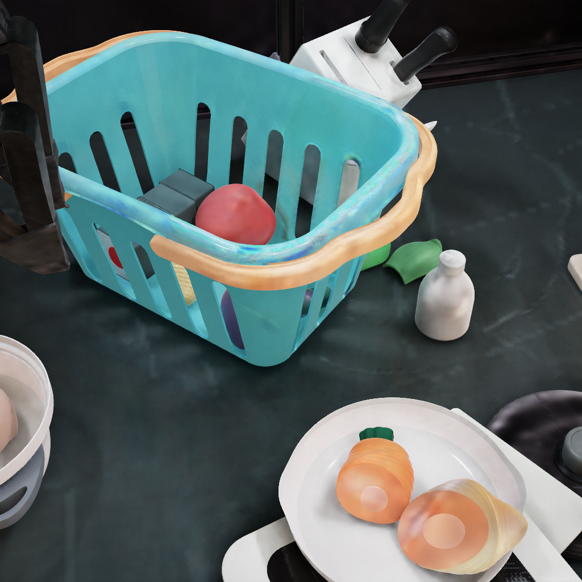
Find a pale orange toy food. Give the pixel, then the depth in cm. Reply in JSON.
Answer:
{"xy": [467, 540], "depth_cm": 39.1}

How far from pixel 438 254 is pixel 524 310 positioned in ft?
0.243

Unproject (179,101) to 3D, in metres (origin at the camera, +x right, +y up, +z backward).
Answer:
(-0.084, 0.142, -0.634)

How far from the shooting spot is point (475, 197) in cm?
68.4

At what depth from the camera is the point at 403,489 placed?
1.370 ft

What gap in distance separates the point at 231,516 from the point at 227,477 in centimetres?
2.6

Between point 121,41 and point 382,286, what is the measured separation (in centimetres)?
26.1

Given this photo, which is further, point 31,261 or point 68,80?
point 68,80

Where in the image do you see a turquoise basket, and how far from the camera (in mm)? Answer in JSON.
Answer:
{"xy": [137, 74], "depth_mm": 615}

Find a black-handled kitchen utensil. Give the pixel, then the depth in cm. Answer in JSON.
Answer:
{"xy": [385, 14], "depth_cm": 57.0}

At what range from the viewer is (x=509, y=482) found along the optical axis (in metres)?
0.433

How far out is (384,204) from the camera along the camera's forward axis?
19.45 inches

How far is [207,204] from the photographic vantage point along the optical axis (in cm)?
60.9

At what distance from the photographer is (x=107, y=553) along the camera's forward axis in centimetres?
45.8

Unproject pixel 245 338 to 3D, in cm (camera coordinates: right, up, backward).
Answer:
(-2.8, -2.9, -52.1)

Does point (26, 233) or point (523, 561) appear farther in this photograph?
point (523, 561)

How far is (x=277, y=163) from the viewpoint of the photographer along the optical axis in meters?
0.677

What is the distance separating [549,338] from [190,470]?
256 mm

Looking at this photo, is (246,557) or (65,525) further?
(65,525)

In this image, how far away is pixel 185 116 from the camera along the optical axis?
639 millimetres

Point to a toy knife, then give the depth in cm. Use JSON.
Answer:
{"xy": [433, 46], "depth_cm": 56.7}
